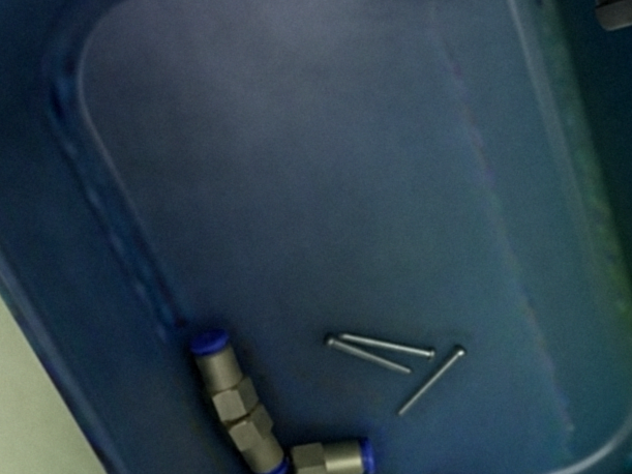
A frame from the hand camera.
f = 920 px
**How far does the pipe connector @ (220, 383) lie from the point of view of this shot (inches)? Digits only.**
11.4

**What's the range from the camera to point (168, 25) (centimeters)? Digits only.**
26.5

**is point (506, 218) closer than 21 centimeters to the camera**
No

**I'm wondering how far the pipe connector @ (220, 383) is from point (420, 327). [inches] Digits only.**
2.7

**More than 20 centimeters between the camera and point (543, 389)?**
Yes

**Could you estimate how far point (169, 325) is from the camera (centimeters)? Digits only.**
29.4

